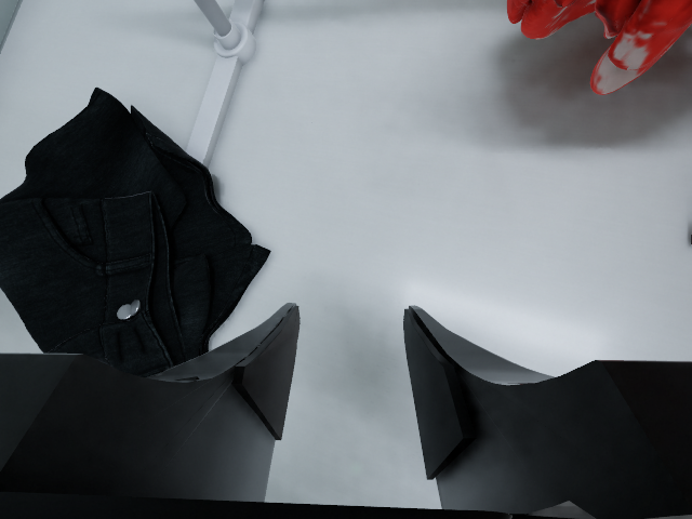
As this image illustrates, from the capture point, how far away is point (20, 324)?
18.34 inches

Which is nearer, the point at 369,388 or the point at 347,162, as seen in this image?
the point at 369,388

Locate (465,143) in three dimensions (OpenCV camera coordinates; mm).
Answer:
(123, -119, 339)

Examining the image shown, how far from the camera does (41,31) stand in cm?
57.2

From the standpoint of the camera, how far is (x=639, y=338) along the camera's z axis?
0.272m

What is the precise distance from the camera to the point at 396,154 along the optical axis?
357 mm

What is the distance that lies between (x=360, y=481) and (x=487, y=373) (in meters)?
0.305

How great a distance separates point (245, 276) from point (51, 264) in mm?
220

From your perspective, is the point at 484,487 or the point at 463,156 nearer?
the point at 484,487

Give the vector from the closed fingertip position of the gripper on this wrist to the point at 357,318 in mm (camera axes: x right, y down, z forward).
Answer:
(9, 43, 196)

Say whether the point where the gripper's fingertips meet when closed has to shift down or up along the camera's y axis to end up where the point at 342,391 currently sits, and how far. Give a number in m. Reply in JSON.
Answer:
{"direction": "down", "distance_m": 0.115}

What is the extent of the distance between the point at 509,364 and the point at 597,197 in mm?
304

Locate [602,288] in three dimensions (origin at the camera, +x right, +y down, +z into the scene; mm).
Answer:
(222, 25, 285)

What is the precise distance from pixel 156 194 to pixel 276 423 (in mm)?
398

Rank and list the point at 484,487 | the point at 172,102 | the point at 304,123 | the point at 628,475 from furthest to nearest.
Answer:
the point at 172,102 > the point at 304,123 > the point at 484,487 > the point at 628,475

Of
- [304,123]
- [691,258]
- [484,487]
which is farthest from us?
[304,123]

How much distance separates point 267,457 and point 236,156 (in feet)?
1.246

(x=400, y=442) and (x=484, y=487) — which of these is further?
(x=400, y=442)

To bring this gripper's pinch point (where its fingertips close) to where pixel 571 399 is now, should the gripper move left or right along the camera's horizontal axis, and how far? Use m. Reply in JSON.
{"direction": "right", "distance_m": 0.023}

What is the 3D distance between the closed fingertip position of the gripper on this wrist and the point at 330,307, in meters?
0.210

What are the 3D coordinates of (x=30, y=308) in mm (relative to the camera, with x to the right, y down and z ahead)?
(-345, 54, 360)

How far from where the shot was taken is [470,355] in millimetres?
83

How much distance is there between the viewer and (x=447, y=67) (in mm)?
358

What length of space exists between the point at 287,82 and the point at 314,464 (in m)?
0.434

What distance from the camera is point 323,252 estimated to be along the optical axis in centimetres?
36.0

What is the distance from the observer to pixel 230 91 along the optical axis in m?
0.425

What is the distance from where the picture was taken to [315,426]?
331mm
